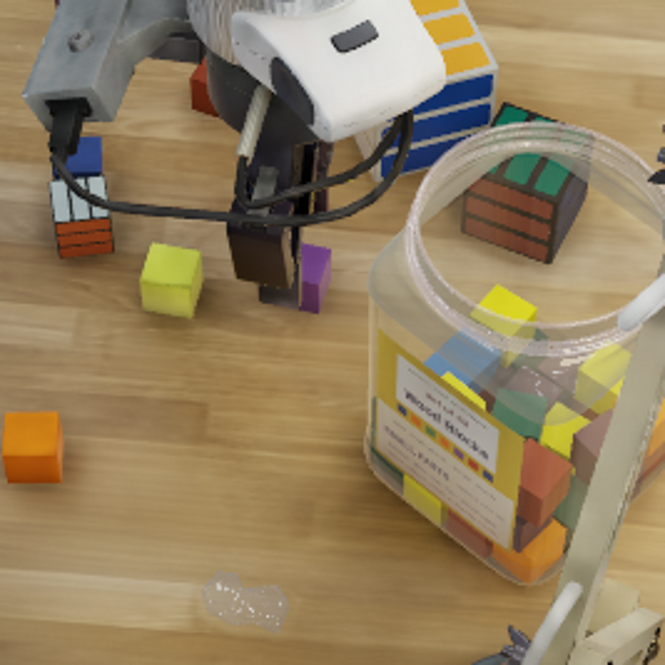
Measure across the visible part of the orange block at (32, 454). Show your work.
Actual span: about 3.4 cm
Endpoints: (32, 413), (32, 482)
Span in the image = 482 - 413 = 69 px
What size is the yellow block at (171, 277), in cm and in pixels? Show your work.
Actual span: about 3.5 cm
Endpoints: (166, 313), (177, 246)
Span in the image = sqrt((177 - 166)^2 + (313 - 246)^2) = 68 px
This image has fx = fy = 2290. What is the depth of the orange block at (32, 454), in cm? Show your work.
Depth = focal length * actual span / span in the image = 2290 * 3.4 / 69 = 112.8 cm
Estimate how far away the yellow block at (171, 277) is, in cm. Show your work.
Depth = focal length * actual span / span in the image = 2290 * 3.5 / 68 = 117.9 cm
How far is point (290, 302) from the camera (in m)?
1.17
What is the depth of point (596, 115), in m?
1.30
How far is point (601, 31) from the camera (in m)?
1.34
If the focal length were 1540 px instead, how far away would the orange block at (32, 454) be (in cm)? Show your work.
Depth = focal length * actual span / span in the image = 1540 * 3.4 / 69 = 75.9 cm
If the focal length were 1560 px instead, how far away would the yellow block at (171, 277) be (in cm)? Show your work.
Depth = focal length * actual span / span in the image = 1560 * 3.5 / 68 = 80.3 cm
